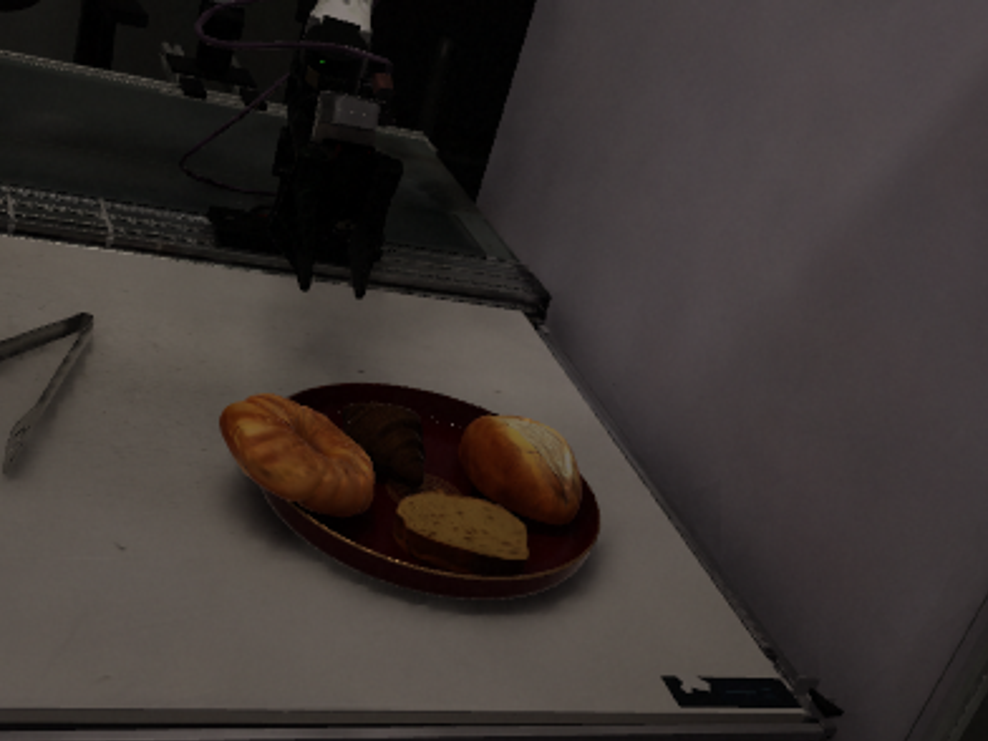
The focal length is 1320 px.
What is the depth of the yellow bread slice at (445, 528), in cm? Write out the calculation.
Physical size ≈ 11.1 cm
Endpoints: (396, 515), (529, 552)
Size in the image = √((529 − 396)² + (552 − 515)²) = 138 px
Distance = focal length × physical size ÷ size in the image = 1320 × 11.1 ÷ 138 = 106.2 cm
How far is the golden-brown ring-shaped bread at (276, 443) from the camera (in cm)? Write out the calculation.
Physical size ≈ 13.2 cm
Endpoints: (221, 415), (372, 491)
Size in the image = √((372 − 221)² + (491 − 415)²) = 169 px
Distance = focal length × physical size ÷ size in the image = 1320 × 13.2 ÷ 169 = 103.1 cm
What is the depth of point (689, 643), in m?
1.074
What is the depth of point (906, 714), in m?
1.047
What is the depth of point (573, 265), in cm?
161.7
